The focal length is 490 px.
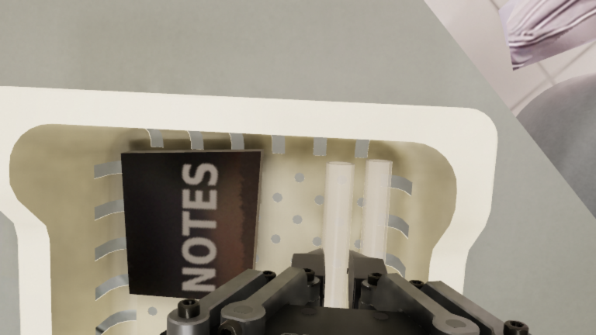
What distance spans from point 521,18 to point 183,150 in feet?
2.084

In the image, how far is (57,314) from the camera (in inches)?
8.40

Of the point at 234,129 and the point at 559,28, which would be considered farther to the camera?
the point at 559,28

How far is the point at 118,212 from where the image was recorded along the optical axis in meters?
0.258

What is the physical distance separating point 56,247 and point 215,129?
3.75 inches

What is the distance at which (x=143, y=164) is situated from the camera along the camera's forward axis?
0.796ft

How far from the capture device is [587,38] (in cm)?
72.8

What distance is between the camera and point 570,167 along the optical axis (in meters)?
0.691

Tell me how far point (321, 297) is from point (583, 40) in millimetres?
734

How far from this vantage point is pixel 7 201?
0.185m

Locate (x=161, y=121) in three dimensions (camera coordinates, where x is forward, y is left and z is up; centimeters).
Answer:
(17.3, 4.8, 1.6)

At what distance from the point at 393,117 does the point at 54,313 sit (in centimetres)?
16.5

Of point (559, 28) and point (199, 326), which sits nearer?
point (199, 326)

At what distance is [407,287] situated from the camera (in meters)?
0.142

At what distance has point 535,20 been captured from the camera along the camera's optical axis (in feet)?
2.343

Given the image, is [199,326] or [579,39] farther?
[579,39]

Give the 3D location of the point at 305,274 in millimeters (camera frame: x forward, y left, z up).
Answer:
(154, -2, -34)
